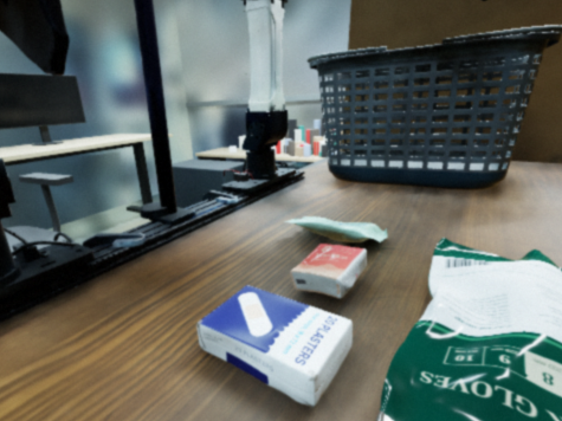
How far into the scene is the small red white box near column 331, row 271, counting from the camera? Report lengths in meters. Depth: 0.313 metres.
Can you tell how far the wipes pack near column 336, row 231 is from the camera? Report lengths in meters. Roughly 0.419 metres from the viewpoint.
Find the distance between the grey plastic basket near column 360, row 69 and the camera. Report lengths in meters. Around 0.639 metres.
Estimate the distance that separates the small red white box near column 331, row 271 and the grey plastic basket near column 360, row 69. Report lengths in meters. That's roughly 0.483 metres.
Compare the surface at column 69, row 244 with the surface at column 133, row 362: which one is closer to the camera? The surface at column 133, row 362, I think.
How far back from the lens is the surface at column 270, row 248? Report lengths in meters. Depth: 0.437 metres.
